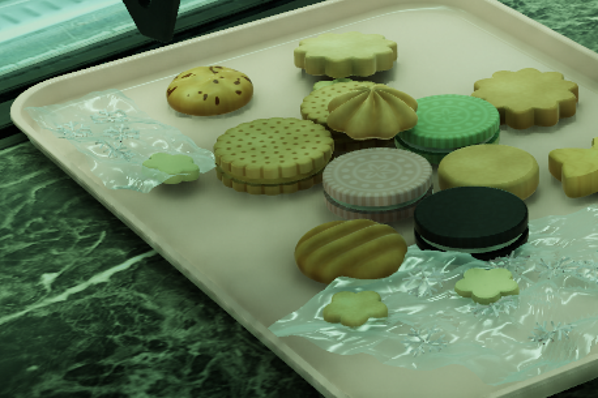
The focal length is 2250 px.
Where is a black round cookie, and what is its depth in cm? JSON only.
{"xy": [503, 214], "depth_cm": 79.2}
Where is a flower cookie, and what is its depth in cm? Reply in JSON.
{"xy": [361, 59], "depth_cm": 91.8}
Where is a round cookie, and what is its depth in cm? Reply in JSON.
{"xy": [264, 149], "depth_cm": 85.2}
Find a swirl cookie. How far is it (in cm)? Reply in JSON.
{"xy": [397, 112], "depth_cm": 85.5}
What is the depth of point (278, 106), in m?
0.91
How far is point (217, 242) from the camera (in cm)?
81.2
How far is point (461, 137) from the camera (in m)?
0.85
